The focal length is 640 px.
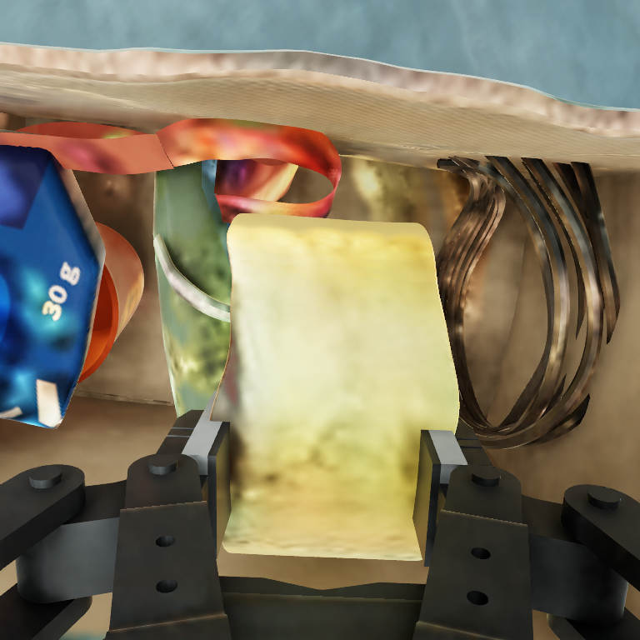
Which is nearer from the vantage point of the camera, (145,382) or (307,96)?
(307,96)

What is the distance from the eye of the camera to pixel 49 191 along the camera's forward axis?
19.2 cm

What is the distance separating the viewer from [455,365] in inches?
10.75

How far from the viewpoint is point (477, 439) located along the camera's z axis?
140 millimetres

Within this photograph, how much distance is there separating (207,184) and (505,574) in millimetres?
161

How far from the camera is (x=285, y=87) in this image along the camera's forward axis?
12.5cm

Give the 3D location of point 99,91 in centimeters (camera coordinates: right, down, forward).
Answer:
(-4.5, -4.6, 12.9)

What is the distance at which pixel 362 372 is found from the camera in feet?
0.440

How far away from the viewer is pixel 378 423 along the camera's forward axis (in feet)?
0.438

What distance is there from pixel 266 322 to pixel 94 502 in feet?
0.162

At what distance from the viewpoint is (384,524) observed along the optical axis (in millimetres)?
142

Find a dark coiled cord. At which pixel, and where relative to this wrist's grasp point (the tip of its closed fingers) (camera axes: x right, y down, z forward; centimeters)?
(499, 175), offset (6.0, -7.8, 6.4)

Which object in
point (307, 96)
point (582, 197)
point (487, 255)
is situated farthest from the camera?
point (487, 255)

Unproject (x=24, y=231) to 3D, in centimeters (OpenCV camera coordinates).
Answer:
(-9.0, -2.7, 19.5)

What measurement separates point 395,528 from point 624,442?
71mm

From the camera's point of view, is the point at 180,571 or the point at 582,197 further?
the point at 582,197

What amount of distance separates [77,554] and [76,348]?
111 millimetres

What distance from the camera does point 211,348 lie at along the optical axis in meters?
0.213

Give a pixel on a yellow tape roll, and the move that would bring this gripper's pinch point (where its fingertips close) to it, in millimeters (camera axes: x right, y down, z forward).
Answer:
(346, 399), offset (5, -12, -18)
